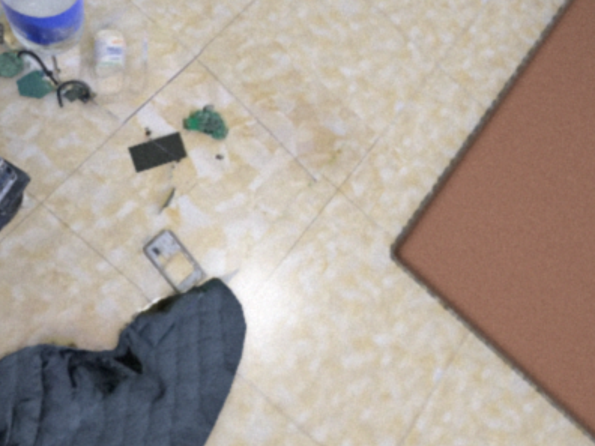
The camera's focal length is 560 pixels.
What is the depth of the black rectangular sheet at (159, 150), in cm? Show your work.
True size: about 12.1 cm
Opposite edges: (132, 160), (181, 144)
Size in the image = sqrt((181 - 132)^2 + (160 - 144)^2) = 52 px
Depth = focal length * true size / size in the image = 560 * 12.1 / 52 = 130.3 cm
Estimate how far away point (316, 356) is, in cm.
133.9
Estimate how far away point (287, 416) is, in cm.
128.7
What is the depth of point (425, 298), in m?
1.458
